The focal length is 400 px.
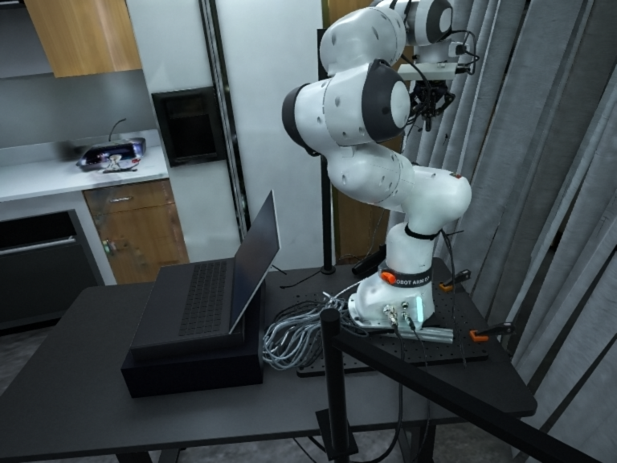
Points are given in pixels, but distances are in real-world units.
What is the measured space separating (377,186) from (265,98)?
4.681 ft

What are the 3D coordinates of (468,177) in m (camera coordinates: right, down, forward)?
(0.601, -0.203, 1.493)

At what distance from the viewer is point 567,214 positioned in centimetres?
255.7

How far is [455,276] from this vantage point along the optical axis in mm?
1161

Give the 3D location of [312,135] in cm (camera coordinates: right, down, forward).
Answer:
(0.6, -15.7, 65.2)

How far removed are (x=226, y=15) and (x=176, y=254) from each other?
51.70 inches

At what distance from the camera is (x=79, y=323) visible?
1.164 metres

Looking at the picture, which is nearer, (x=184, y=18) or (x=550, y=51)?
(x=550, y=51)

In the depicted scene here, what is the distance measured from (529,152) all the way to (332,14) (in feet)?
4.009

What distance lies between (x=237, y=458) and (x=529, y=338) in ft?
4.039

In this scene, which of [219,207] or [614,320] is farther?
[219,207]

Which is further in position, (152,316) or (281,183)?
(281,183)

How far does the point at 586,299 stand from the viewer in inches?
88.91

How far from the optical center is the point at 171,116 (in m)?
1.878

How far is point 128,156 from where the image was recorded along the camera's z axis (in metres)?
2.406

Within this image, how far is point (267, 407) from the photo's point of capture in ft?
2.816

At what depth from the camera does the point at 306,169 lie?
84.92 inches
